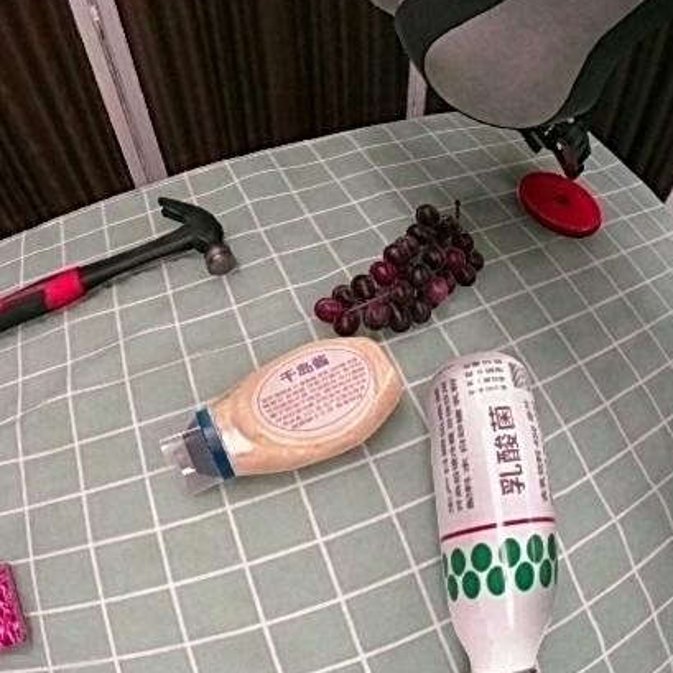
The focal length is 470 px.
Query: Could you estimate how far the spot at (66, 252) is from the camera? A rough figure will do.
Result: About 40 centimeters.
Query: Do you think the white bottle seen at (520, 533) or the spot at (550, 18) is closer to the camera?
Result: The spot at (550, 18).
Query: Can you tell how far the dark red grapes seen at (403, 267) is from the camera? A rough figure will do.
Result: About 37 centimeters.
